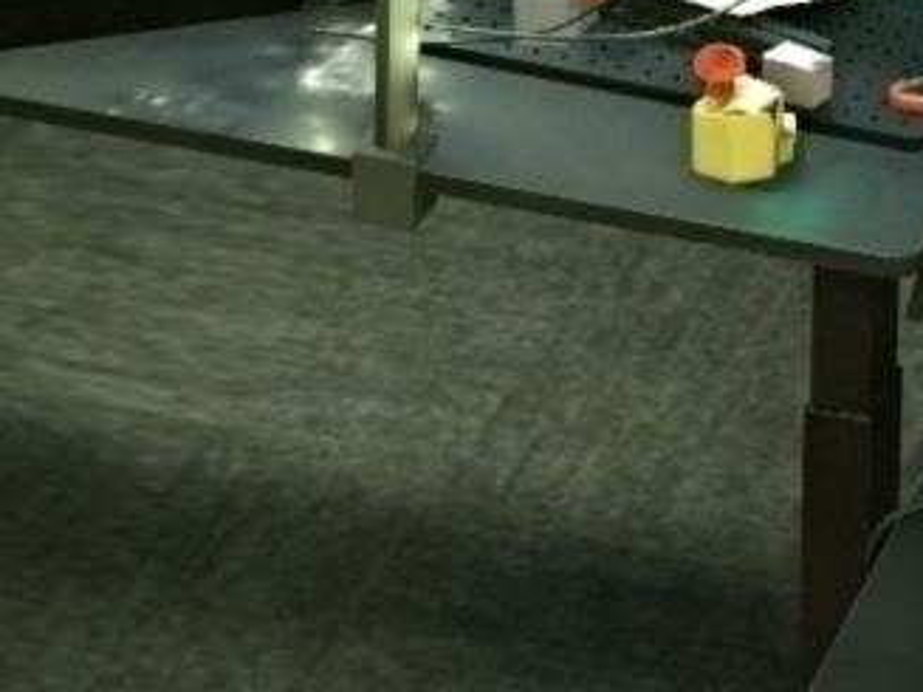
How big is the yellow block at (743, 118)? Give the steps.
True span ≈ 9.5 cm
Edges: (743, 57), (743, 182)
Apparent span = 182 − 57 = 125 px
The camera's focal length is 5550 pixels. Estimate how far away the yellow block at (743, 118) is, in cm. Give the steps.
Depth = focal length × true span / apparent span = 5550 × 9.5 / 125 = 421.8 cm
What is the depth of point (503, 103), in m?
4.284
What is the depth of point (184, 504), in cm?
528.4
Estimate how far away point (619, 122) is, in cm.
426.3
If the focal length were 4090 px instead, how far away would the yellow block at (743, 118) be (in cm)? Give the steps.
Depth = focal length × true span / apparent span = 4090 × 9.5 / 125 = 310.8 cm
